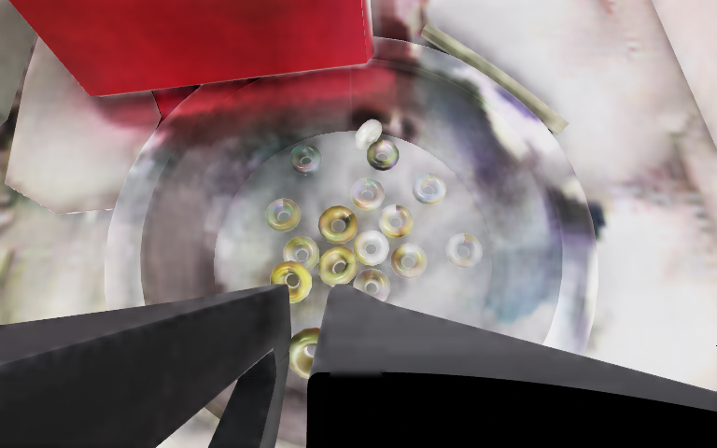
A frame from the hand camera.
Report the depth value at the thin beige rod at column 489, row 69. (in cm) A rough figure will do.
10 centimetres
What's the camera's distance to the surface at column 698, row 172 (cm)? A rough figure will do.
10 centimetres
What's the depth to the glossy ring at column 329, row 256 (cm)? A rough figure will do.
10 centimetres
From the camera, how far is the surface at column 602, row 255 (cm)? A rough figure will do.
9 centimetres
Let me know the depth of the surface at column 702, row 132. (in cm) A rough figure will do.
10 centimetres
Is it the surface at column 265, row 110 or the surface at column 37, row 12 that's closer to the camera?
the surface at column 37, row 12
